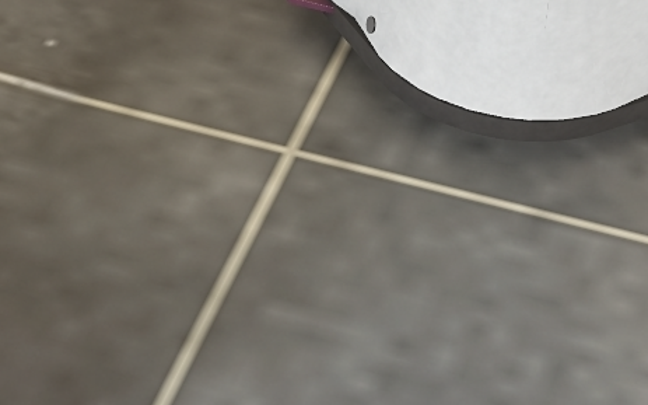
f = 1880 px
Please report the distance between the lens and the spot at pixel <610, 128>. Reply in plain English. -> The camera is 33.4 inches from the spot at pixel <610, 128>.
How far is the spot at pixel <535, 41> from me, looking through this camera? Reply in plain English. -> 32.0 inches, roughly.
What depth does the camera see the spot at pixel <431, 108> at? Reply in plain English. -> Approximately 33.1 inches.
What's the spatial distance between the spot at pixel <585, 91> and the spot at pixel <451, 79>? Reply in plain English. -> Around 2.3 inches, point to point.
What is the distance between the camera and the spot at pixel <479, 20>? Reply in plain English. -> It's 32.0 inches away.
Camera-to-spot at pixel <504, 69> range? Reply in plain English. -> That's 32.3 inches.
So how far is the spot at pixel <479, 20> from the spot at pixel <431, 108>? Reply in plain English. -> I get 2.0 inches.
